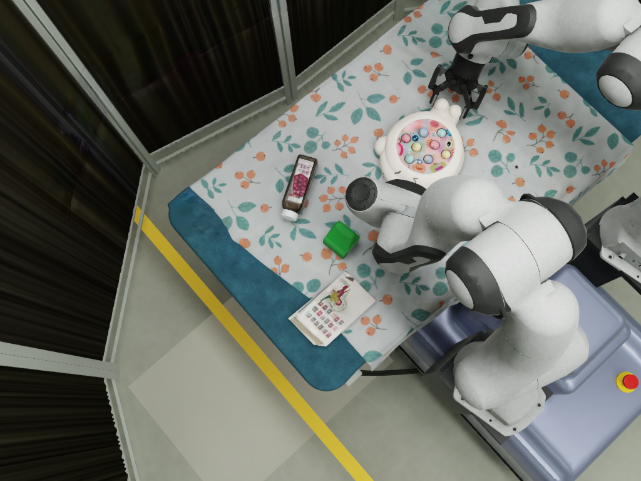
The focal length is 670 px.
1. The dark brown bottle at pixel (305,168) from the green toy block at pixel (342,242), distance, in m?
0.21m
2. In the actual world, the white printed flat pack at pixel (313,322) is how far from pixel (256,162), in m?
0.44m
3. Which one is more distant from the lens: the white printed flat pack at pixel (313,322) or pixel (545,222)?
the white printed flat pack at pixel (313,322)
4. Distance of the dark brown bottle at pixel (305,168) from the lens, in m?
1.66m
5. Can you tell if pixel (540,462) is closer to the camera than the green toy block at pixel (342,242)? Yes or no?
no
